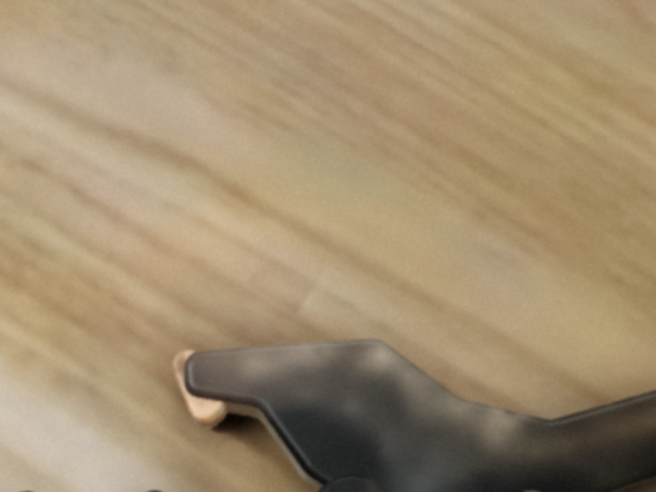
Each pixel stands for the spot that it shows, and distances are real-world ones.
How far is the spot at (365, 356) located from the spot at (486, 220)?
4.8 cm
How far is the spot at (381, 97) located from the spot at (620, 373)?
7.9 cm
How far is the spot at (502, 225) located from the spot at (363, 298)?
3.5 cm
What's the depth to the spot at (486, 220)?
21.4 cm
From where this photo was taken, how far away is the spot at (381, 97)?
22.2 cm
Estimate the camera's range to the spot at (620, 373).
20.5 cm
